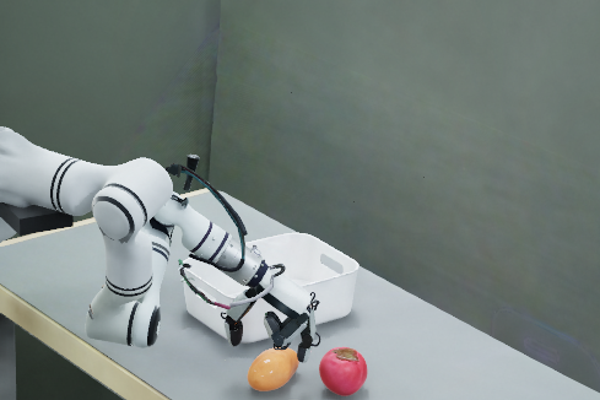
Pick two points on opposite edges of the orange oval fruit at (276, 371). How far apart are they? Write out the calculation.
Physical size ≈ 6.5 cm
Endpoints: (259, 354), (287, 382)
Apparent size = sqrt((287 - 259)^2 + (382 - 354)^2) = 40 px
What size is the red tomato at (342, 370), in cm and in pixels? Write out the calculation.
Physical size ≈ 8.2 cm
Endpoints: (326, 387), (360, 353)
Apparent size = sqrt((360 - 326)^2 + (387 - 353)^2) = 48 px
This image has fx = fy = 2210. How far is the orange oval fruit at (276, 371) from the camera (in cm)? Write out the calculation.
Depth = focal length * physical size / apparent size = 2210 * 6.5 / 40 = 359.1 cm
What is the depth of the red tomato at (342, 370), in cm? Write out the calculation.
Depth = focal length * physical size / apparent size = 2210 * 8.2 / 48 = 377.5 cm
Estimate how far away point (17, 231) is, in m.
3.29
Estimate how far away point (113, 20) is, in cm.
456.6
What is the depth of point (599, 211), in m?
3.88
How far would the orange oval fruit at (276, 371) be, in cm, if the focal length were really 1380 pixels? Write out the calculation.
Depth = focal length * physical size / apparent size = 1380 * 6.5 / 40 = 224.2 cm
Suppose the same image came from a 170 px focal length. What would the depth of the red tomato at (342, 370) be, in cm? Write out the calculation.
Depth = focal length * physical size / apparent size = 170 * 8.2 / 48 = 29.0 cm
